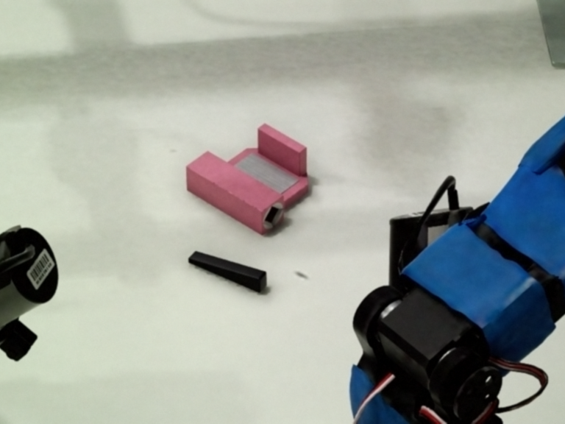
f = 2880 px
Q: What distance separates point (564, 215) from the wedge at (256, 276) in feet?
A: 1.1
Q: What distance separates point (449, 153) from point (563, 380) in feet?
A: 0.6
Q: What distance separates point (218, 1) from point (235, 262) in feet?
A: 0.8
Q: What distance separates point (555, 348) from point (182, 243) in feet?
A: 0.7
Q: Give the depth of point (218, 1) relative to the camera. Report lengths in feet.
A: 5.4
Q: Tell me the distance from the camera to the wedge at (256, 276). Report lengths in feet.
A: 4.8
